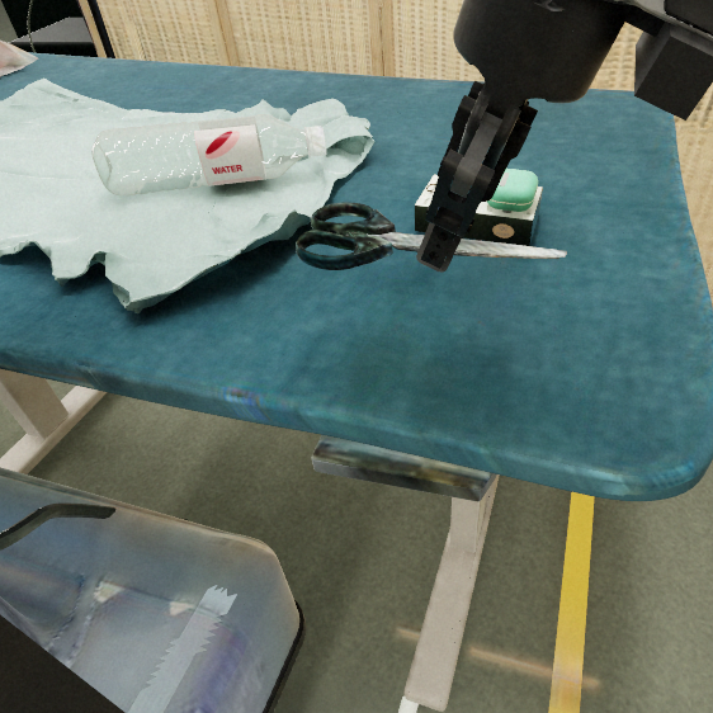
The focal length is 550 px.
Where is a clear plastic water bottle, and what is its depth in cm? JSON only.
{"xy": [128, 155], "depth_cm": 54.2}
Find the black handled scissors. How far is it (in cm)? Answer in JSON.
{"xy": [360, 235], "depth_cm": 37.0}
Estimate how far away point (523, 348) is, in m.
0.41
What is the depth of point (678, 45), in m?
0.22
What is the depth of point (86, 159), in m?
0.66
